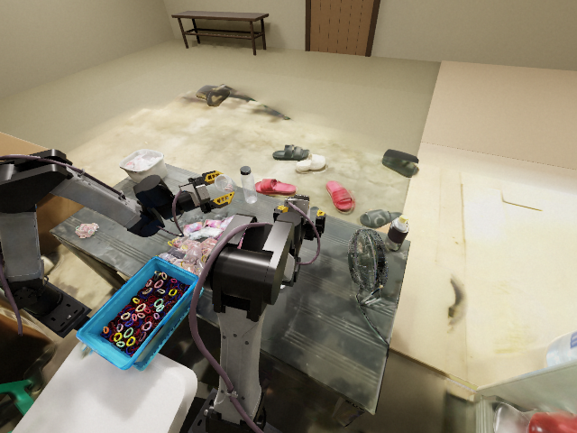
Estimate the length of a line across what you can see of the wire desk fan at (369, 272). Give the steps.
Physical size: about 19.8 cm
Edge pixels: (363, 228), (373, 301)
Size in the image = sqrt((373 - 363)^2 + (301 - 228)^2) = 74 px
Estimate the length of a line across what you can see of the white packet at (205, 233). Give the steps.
Physical size: about 11.1 cm
Edge pixels: (188, 235), (221, 232)
Size in the image = sqrt((221 - 188)^2 + (235 - 232)^2) = 33 px
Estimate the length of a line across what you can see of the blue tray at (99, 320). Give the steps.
Physical size: about 17.7 cm
Edge pixels: (116, 291), (172, 333)
Size in the image = sqrt((172 - 116)^2 + (333 - 291)^2) = 70 px
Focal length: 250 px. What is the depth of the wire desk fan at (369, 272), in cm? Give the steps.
Distance from the camera = focal length * physical size / size in the image = 250 * 19.8 / 74 = 66.9 cm
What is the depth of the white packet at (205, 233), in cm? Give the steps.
Distance from the camera = focal length * physical size / size in the image = 250 * 11.1 / 33 = 84.1 cm
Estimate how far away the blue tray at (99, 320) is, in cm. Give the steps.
Distance from the camera = focal length * physical size / size in the image = 250 * 17.7 / 70 = 63.2 cm
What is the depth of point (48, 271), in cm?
124.1
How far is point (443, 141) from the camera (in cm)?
188.1
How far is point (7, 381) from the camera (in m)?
0.90
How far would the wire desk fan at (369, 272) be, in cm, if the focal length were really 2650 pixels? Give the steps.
Distance from the camera = focal length * physical size / size in the image = 2650 * 19.8 / 74 = 709.1 cm
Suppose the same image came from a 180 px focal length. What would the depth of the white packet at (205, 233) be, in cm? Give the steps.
Distance from the camera = focal length * physical size / size in the image = 180 * 11.1 / 33 = 60.5 cm
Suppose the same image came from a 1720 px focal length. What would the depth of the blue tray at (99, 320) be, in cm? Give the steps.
Distance from the camera = focal length * physical size / size in the image = 1720 * 17.7 / 70 = 434.9 cm
